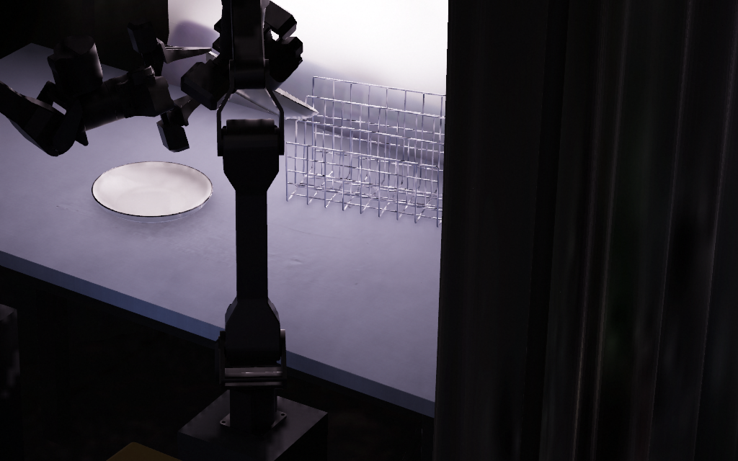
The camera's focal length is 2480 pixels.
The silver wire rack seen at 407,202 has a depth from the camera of three hundred seventy centimetres.
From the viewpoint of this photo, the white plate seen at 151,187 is three hundred seventy-four centimetres away.
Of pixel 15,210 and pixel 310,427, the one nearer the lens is pixel 310,427.
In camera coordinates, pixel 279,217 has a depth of three hundred sixty-eight centimetres.
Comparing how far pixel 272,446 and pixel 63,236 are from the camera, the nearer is pixel 272,446.
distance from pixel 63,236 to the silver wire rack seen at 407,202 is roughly fifty-one centimetres
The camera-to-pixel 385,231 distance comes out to three hundred sixty-five centimetres.
